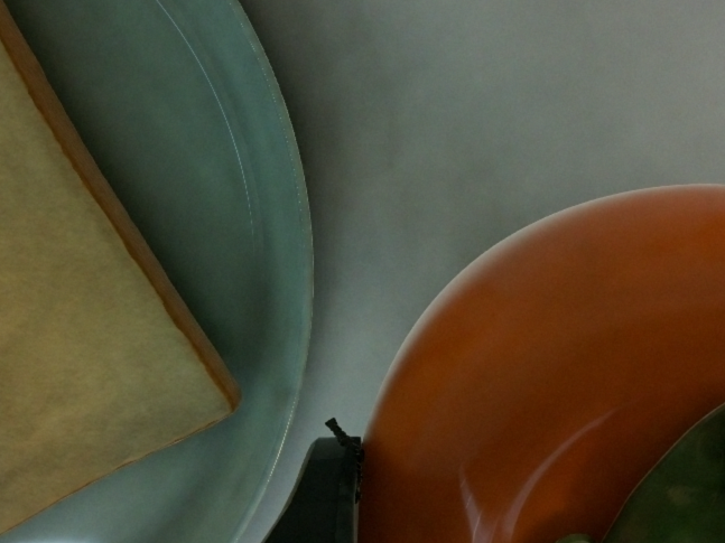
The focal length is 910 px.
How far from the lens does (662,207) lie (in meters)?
0.099

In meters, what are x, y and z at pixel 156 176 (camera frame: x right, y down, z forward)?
(-0.039, -0.018, 0.173)

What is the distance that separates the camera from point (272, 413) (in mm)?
164

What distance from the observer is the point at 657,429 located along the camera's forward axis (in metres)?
0.093

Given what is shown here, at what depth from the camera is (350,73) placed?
0.580 ft

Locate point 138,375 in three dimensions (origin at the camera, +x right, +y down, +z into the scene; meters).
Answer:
(-0.038, 0.018, 0.153)

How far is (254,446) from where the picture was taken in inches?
6.58

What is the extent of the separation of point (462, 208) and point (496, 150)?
13 millimetres

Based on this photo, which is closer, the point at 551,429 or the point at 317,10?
the point at 551,429

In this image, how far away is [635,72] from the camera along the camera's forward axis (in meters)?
0.180

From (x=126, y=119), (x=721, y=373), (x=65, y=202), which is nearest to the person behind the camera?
(x=721, y=373)

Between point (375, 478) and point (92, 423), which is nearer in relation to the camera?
point (375, 478)

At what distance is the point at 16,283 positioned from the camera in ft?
0.499

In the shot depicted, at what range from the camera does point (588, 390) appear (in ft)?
0.297

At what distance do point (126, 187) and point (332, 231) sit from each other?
1.59 inches

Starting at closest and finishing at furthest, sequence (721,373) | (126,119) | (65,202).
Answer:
(721,373) < (65,202) < (126,119)

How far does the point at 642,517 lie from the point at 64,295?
0.101 meters

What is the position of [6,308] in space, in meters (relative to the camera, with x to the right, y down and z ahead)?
(-0.060, 0.006, 0.152)

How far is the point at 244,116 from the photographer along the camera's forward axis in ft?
0.557

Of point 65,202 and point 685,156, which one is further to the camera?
point 685,156

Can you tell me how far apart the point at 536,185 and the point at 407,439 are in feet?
0.307
